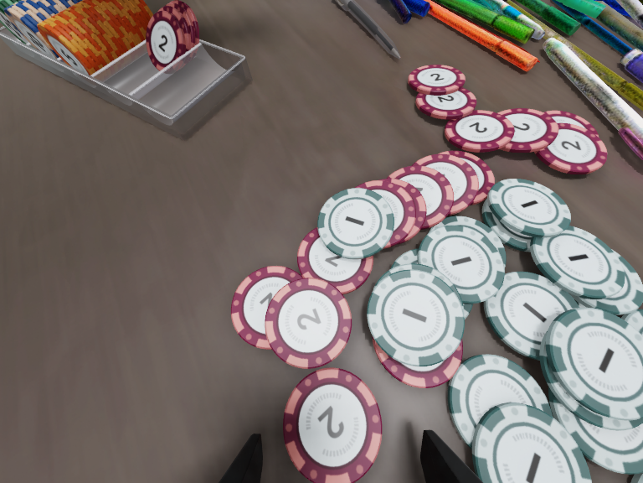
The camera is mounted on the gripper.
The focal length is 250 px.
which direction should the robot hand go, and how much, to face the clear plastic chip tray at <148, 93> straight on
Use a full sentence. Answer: Aiming the tool tip at the clear plastic chip tray at <148, 93> without moving forward requires 128 mm to the left and 148 mm up.
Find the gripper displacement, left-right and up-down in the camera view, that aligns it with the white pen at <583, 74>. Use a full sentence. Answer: The sideways and vertical offset from the gripper's axis to the white pen at <583, 74> is 177 mm to the right and 162 mm up.
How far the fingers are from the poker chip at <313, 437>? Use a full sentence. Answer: Distance from the claw tips to the poker chip at <313, 437> is estimated at 13 mm.
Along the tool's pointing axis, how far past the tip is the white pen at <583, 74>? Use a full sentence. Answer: Along the tool axis, the white pen at <583, 74> sits beyond the tool tip by 134 mm.
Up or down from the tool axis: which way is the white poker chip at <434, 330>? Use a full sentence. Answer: To aim directly at the white poker chip at <434, 330>, the end effector must shift, in its own frame, up.
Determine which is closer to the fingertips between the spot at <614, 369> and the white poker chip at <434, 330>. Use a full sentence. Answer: Relative to the fingertips, the closer of the spot at <614, 369> and the white poker chip at <434, 330> is the white poker chip at <434, 330>.
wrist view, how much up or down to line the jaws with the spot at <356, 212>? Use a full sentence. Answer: The up/down offset of the spot at <356, 212> from the tool axis, in the tool frame, is 75 mm up.
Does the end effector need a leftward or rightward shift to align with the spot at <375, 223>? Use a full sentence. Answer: Relative to the end effector, the spot at <375, 223> falls on the right.
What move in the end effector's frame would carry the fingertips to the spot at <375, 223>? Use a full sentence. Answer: In the gripper's frame, the offset from the fingertips to the spot at <375, 223> is 20 mm to the right, 70 mm up and 57 mm forward.
